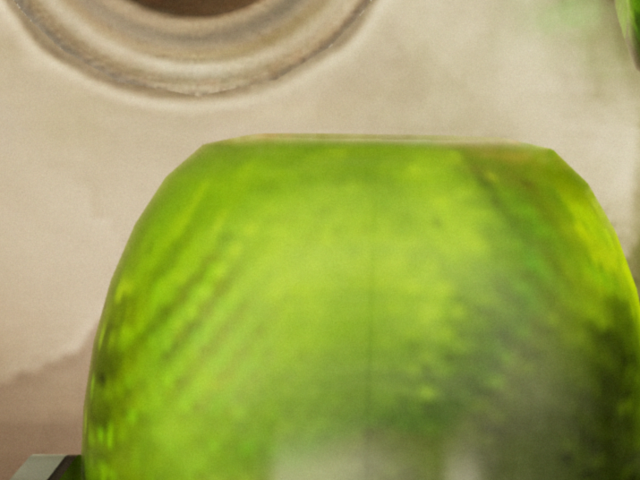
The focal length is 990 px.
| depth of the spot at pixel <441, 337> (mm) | 117 |
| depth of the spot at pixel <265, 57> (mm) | 266 |
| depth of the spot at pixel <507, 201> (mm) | 123 |
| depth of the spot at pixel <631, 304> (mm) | 131 |
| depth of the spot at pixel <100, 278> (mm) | 268 |
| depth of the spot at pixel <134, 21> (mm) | 265 |
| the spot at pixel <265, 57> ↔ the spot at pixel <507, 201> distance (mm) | 154 |
